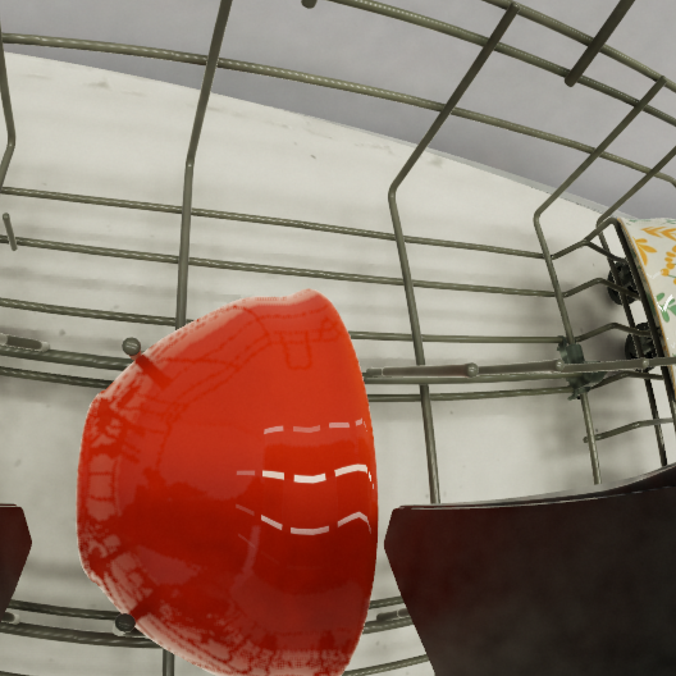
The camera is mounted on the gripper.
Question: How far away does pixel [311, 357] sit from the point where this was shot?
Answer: 10.4 centimeters

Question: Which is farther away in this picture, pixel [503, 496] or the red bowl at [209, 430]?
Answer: pixel [503, 496]

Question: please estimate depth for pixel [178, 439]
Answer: 9.5 centimeters

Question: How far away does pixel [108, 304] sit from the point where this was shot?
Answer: 22.4 centimeters

